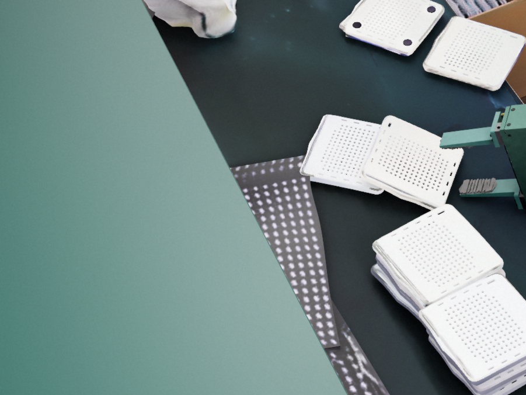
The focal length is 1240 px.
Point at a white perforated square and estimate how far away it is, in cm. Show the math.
Location: (433, 141)
Opposite edges: (371, 146), (452, 181)
Size in pixels = √((452 - 371)² + (181 - 146)²) = 88 px
Physical size ≈ 11.7 cm
Depth = focal length · physical size / size in pixels = 1240 · 11.7 / 88 = 164.9 cm
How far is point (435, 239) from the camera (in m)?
1.505
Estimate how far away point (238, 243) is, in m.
0.866
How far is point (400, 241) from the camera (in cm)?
150.5
